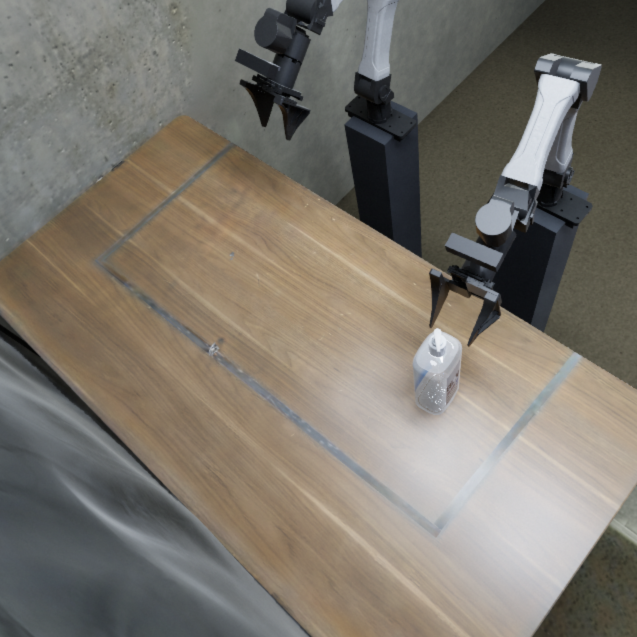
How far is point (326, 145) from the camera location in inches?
93.45

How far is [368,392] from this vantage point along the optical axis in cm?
125.6

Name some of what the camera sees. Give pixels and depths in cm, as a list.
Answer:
- large plastic dispenser (426, 368): 105.8 cm

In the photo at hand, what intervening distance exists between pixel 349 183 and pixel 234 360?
1.49 meters

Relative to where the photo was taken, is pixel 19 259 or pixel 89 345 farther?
pixel 19 259

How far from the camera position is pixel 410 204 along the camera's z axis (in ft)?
6.24

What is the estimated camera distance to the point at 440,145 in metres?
2.73

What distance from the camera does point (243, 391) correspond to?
130.5 cm

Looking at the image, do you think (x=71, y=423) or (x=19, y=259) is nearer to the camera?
(x=71, y=423)

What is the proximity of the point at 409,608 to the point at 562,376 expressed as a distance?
0.53 metres

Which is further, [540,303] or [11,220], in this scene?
[540,303]

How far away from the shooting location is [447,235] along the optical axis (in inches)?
97.63

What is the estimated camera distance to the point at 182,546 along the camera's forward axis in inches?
32.85

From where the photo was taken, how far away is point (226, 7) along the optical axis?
1707 mm

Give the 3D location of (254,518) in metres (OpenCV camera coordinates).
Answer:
(-0.122, 0.381, 1.167)

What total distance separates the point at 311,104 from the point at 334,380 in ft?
4.16

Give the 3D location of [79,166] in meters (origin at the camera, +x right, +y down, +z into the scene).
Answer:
(-0.629, -0.401, 1.633)

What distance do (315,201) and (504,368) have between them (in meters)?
0.63
